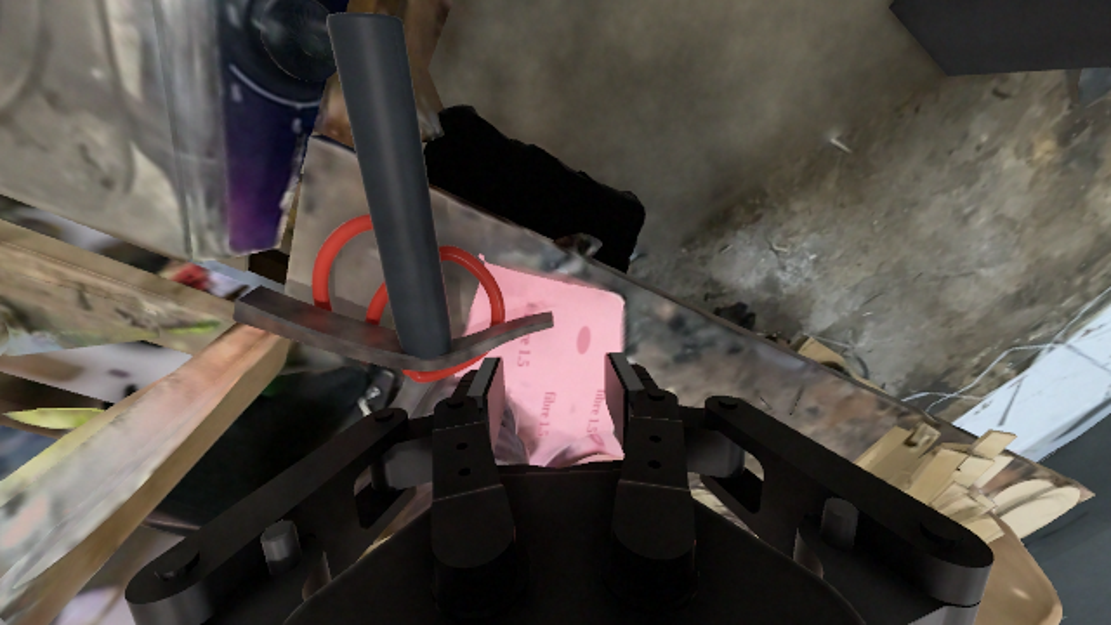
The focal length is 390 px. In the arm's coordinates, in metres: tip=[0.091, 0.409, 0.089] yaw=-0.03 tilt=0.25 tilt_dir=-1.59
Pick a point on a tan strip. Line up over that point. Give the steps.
Tan strip: pixel (945, 460)
Spot straight below the gripper: (550, 280)
Error right in the picture ≈ 0.273 m
Error up in the picture ≈ -0.132 m
Picture right, in the arm's axes = (cos(yaw), sin(yaw)) = (cos(-0.03), sin(-0.03)) = (1.000, -0.030)
Picture up, in the arm's axes = (-sin(yaw), cos(yaw)) = (0.030, 1.000)
Move = error right × picture right + error up × picture up = 0.273 × (1.000, -0.030) + (-0.132) × (0.030, 1.000) = (0.269, -0.140) m
Goal = tip + move = (0.091, 0.409) + (0.269, -0.140) = (0.360, 0.269) m
Distance to move = √(0.269² + (-0.140)²) = 0.303 m
Lined up before moving (within 0.02 m)? 0.303 ≥ 0.02, so no
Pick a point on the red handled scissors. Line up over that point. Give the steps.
Red handled scissors: pixel (351, 230)
Spot straight below the gripper: (550, 280)
Error right in the picture ≈ -0.108 m
Error up in the picture ≈ 0.038 m
Picture right, in the arm's axes = (cos(yaw), sin(yaw)) = (cos(-0.03), sin(-0.03)) = (1.000, -0.030)
Picture up, in the arm's axes = (-sin(yaw), cos(yaw)) = (0.030, 1.000)
Move = error right × picture right + error up × picture up = -0.108 × (1.000, -0.030) + 0.038 × (0.030, 1.000) = (-0.107, 0.041) m
Goal = tip + move = (0.091, 0.409) + (-0.107, 0.041) = (-0.016, 0.450) m
Distance to move = √((-0.107)² + 0.041²) = 0.115 m
Lined up before moving (within 0.02 m)? 0.115 ≥ 0.02, so no
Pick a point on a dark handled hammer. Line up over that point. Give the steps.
Dark handled hammer: pixel (370, 40)
Spot straight below the gripper: (550, 280)
Error right in the picture ≈ -0.068 m
Error up in the picture ≈ 0.120 m
Picture right, in the arm's axes = (cos(yaw), sin(yaw)) = (cos(-0.03), sin(-0.03)) = (1.000, -0.030)
Picture up, in the arm's axes = (-sin(yaw), cos(yaw)) = (0.030, 1.000)
Move = error right × picture right + error up × picture up = -0.068 × (1.000, -0.030) + 0.120 × (0.030, 1.000) = (-0.064, 0.122) m
Goal = tip + move = (0.091, 0.409) + (-0.064, 0.122) = (0.027, 0.531) m
Distance to move = √((-0.064)² + 0.122²) = 0.138 m
Lined up before moving (within 0.02 m)? 0.138 ≥ 0.02, so no
